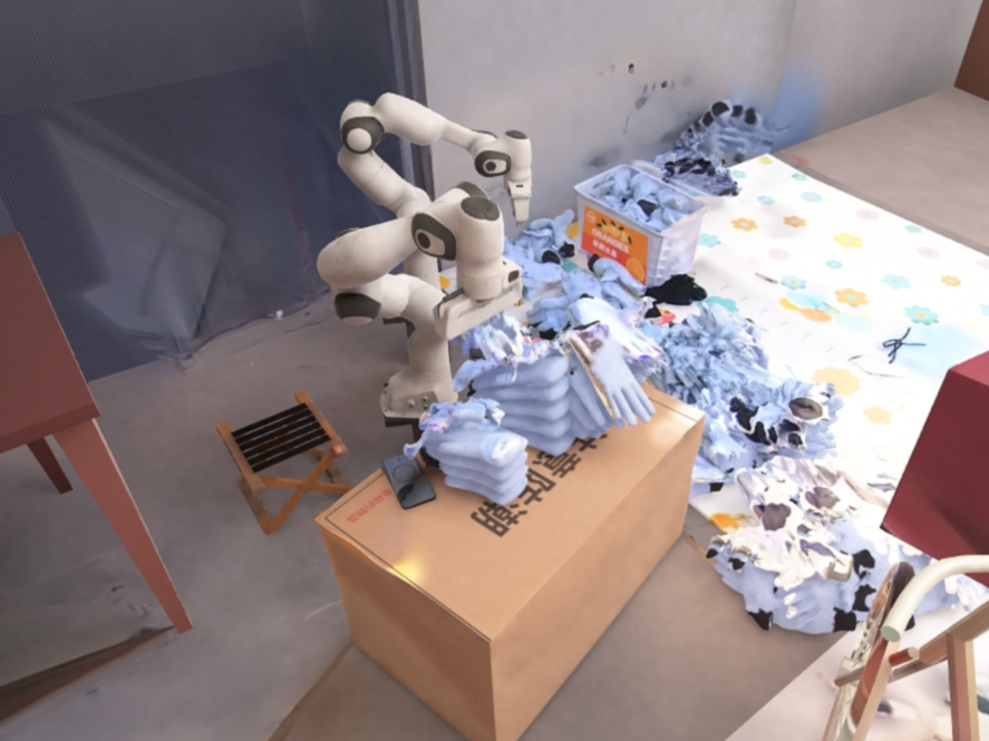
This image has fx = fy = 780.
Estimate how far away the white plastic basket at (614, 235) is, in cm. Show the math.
Actual size ≈ 53.0 cm
Edge pixels: (577, 194), (694, 254)
Size in pixels = √((694 - 577)² + (254 - 194)²) = 131 px
Depth = focal length · actual size / size in pixels = 780 · 53.0 / 131 = 315.6 cm
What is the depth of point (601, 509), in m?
1.622
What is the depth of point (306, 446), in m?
2.105
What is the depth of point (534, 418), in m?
1.733
